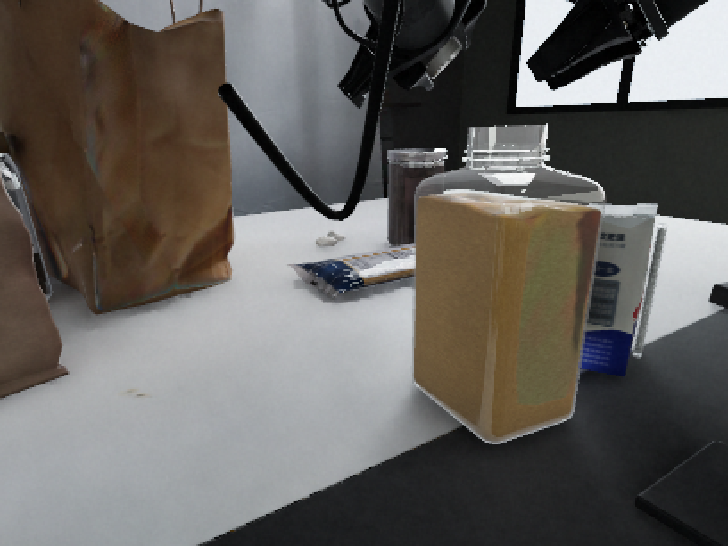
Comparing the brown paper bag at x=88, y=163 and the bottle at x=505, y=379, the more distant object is the brown paper bag.
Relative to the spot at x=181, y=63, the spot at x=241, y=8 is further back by 57.8 cm.
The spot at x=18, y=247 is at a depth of 28.7 cm.
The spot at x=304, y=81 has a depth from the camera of 108.7 cm.
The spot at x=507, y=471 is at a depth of 22.0 cm.
